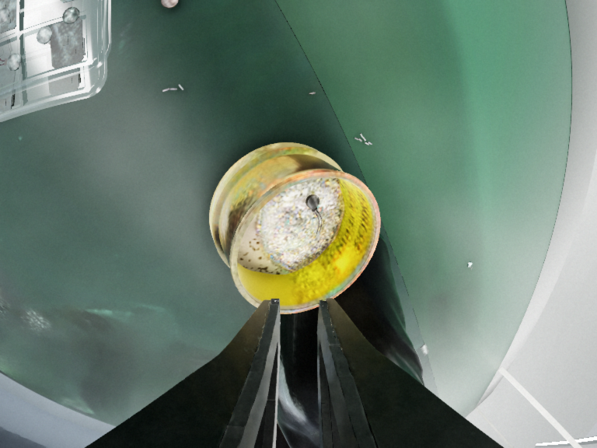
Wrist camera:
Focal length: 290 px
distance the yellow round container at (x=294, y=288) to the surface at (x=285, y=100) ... 0.106 meters
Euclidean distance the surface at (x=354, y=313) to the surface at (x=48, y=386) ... 0.255 meters
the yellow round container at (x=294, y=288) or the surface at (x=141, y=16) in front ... The surface at (x=141, y=16)
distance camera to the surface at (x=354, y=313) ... 0.155 meters
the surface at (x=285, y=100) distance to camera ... 0.144 meters
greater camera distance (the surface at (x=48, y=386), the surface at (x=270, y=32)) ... The surface at (x=48, y=386)
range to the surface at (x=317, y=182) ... 0.160 meters
